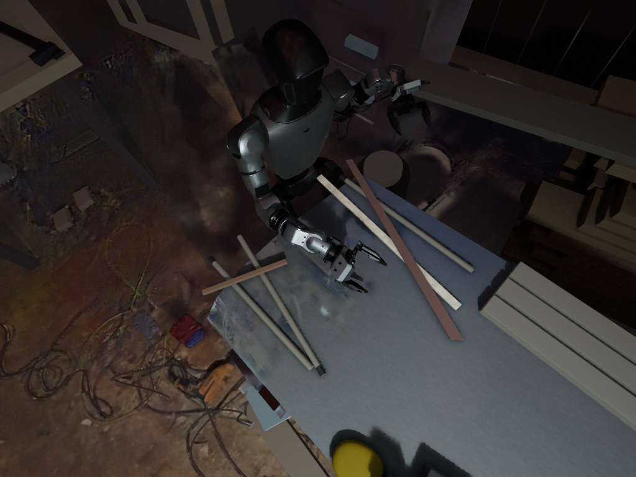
As the crow flies, the small block at (81, 194) to the white lath at (342, 198) is 1809 mm.
The additional distance from the camera to the small block at (81, 194), beyond the white lath at (342, 198), is 997 mm.
Taking depth into account, the spot at (614, 449) and the dusty-pink strip at (456, 333) are 363 mm apart.
In this photo, of the pale dowel at (235, 286) and the dusty-pink strip at (456, 333), the more distant one is the pale dowel.
The camera sees the spot at (301, 258) at a depth of 957 mm.
